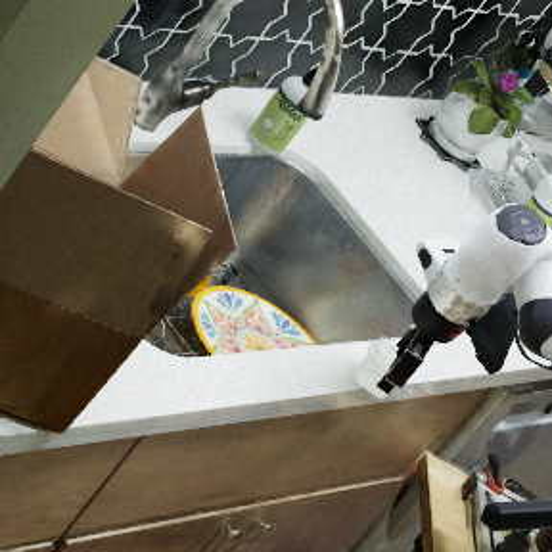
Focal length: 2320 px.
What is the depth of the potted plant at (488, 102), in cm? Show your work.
True size ~ 17.2 cm
Edge pixels: (456, 148), (513, 68)
Size in the image = sqrt((513 - 456)**2 + (148 - 68)**2) = 98 px
Distance = focal length * true size / size in the image = 2320 * 17.2 / 98 = 407.2 cm
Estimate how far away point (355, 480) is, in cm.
358.6
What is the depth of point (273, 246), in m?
3.77
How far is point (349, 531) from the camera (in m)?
3.73
